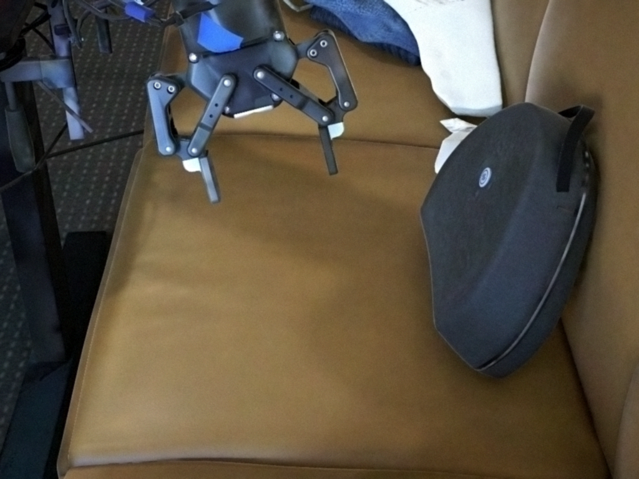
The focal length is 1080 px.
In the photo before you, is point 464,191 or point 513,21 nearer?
point 464,191

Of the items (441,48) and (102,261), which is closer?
(441,48)

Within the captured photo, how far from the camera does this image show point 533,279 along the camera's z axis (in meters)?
1.02

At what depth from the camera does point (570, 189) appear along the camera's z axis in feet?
3.36

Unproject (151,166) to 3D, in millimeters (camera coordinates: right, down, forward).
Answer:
(-219, -95, 1408)

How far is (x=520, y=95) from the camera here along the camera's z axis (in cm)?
149.3

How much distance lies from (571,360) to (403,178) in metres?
0.35

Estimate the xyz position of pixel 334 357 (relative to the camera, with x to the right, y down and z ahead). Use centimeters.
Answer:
(1.6, 12.3, 111.6)

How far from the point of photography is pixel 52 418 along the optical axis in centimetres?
157.2

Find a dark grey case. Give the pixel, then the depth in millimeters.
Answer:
(525, 157), 1039 millimeters

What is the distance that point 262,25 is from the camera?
0.75 meters

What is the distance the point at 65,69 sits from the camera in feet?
4.18

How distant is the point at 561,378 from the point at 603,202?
213 mm

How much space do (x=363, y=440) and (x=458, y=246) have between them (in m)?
0.22

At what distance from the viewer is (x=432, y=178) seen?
141.5 cm

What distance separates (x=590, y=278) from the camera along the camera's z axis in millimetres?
1065

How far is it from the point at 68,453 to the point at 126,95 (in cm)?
156.1
